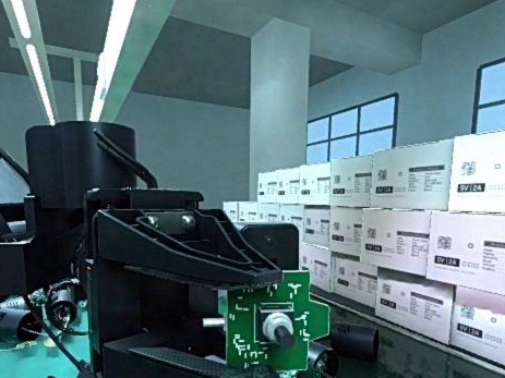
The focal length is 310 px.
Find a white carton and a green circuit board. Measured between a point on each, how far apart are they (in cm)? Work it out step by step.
White carton: at (321, 272), depth ≈ 88.5 cm
Green circuit board: at (284, 321), depth ≈ 10.5 cm
Gap across the image ≈ 25.2 cm
Depth gap = 88.5 − 10.5 = 78.0 cm
Straight-line distance = √(gap across the image² + depth gap²) = √(25.2² + 78.0²) = 82.0 cm
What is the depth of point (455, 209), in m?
0.502
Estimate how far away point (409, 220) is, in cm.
57.7
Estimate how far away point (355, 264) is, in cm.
78.0
